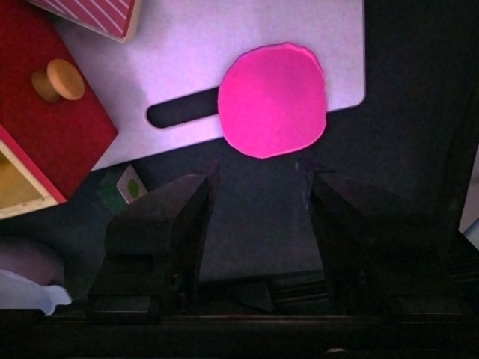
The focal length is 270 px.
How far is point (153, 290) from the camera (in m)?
0.069
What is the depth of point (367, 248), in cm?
7.7
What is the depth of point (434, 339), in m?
0.060
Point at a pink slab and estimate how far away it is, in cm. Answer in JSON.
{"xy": [252, 107], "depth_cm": 21.4}
